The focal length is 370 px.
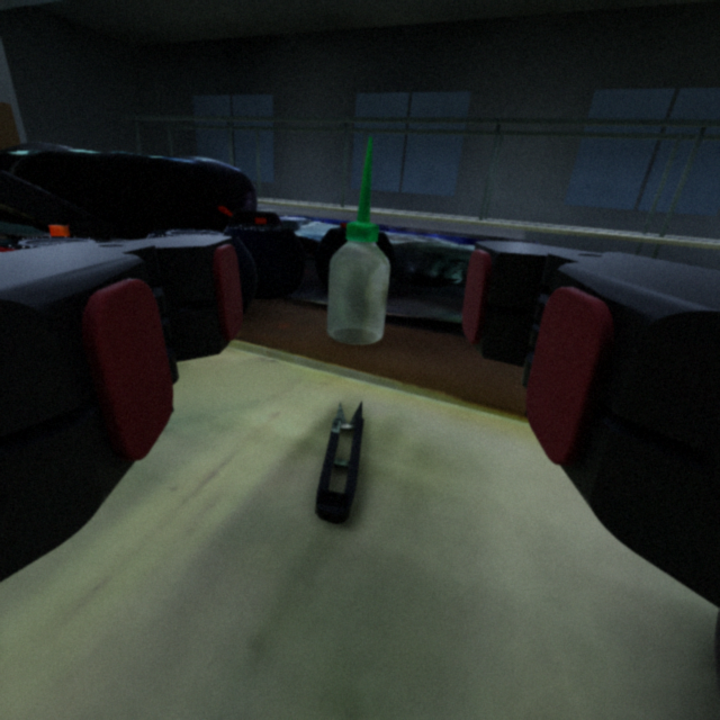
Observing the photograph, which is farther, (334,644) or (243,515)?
(243,515)

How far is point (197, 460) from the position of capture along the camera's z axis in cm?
23.6

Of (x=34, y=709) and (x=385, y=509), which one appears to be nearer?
(x=34, y=709)

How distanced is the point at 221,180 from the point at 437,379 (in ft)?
2.564

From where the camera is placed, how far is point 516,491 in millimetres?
232

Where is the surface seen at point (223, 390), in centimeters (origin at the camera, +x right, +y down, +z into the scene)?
(-11.8, 2.7, 31.8)

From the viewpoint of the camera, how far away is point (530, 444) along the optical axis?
0.915 ft

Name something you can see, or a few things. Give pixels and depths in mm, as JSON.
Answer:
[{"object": "translucent squeeze bottle", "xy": [356, 312], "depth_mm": 385}]

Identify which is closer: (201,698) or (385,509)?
(201,698)

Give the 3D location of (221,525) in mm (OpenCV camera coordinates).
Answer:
(-72, 86, 192)

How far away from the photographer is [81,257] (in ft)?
0.260

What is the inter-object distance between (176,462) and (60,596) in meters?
0.086

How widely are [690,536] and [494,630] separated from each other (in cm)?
13.4

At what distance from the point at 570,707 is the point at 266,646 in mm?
114

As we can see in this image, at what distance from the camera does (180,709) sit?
12.4 cm

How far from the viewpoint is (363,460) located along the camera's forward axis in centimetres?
24.8

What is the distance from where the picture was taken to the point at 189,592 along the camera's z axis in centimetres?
16.0

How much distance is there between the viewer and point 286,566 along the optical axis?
0.572 ft
